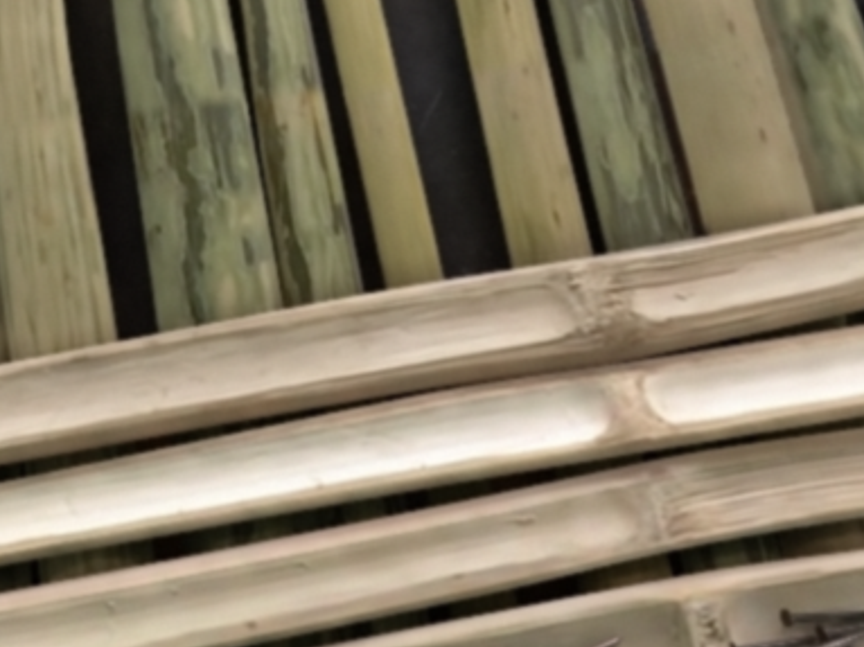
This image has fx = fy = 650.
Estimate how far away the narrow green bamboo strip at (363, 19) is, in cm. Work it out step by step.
True size ≈ 1.8 cm
Edges: (329, 27), (383, 15)
Size in the image = √((383 - 329)² + (27 - 15)²) = 55 px
Distance = focal length · true size / size in the image = 650 · 1.8 / 55 = 21.3 cm
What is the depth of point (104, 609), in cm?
17.2
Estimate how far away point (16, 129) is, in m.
0.21
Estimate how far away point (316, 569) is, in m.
0.17
